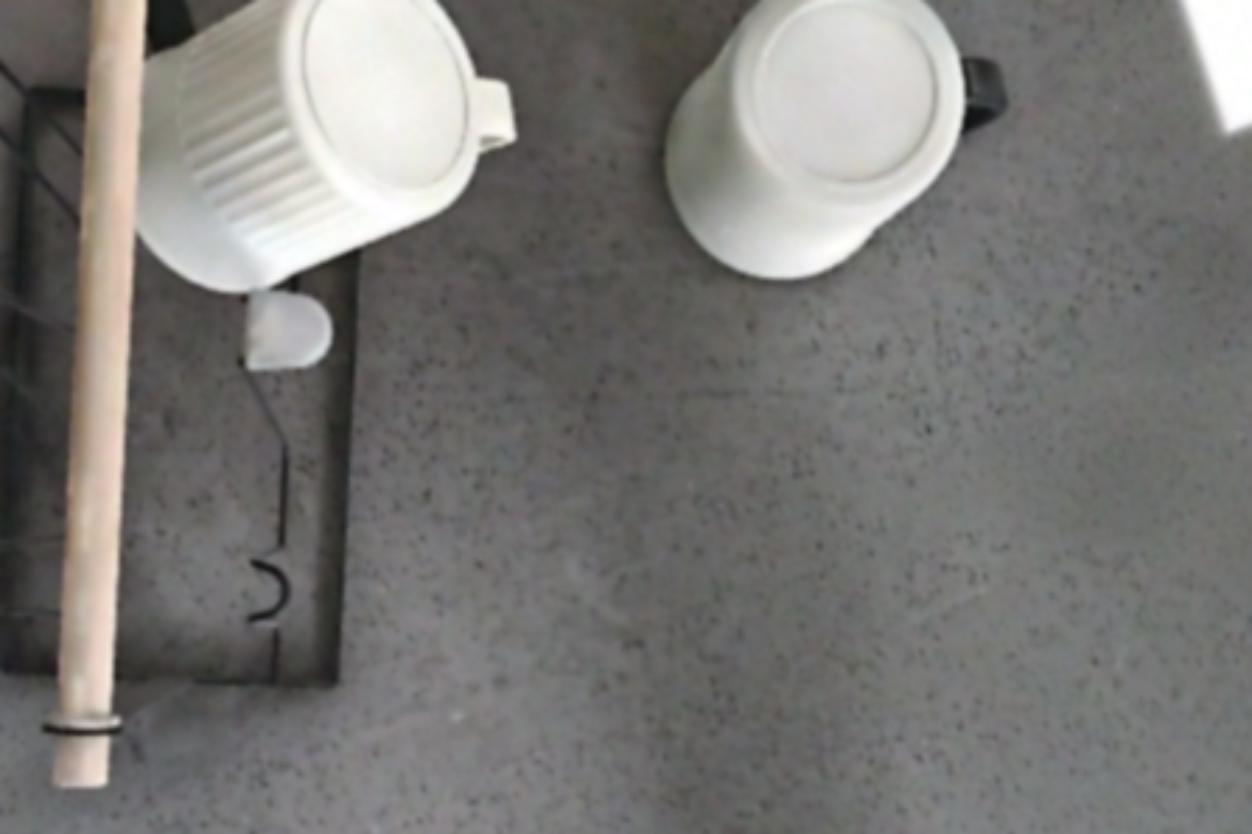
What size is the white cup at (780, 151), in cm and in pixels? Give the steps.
Real size ~ 11.8 cm
Edges: (693, 234), (932, 11)
Size in the image = sqrt((932 - 693)**2 + (234 - 11)**2) = 327 px
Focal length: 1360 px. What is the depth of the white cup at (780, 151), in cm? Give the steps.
Depth = focal length * real size / size in the image = 1360 * 11.8 / 327 = 49.1 cm
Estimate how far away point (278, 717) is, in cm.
54.1
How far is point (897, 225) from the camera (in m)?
0.56
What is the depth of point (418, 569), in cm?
54.5
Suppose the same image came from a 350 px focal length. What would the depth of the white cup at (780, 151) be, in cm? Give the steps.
Depth = focal length * real size / size in the image = 350 * 11.8 / 327 = 12.6 cm
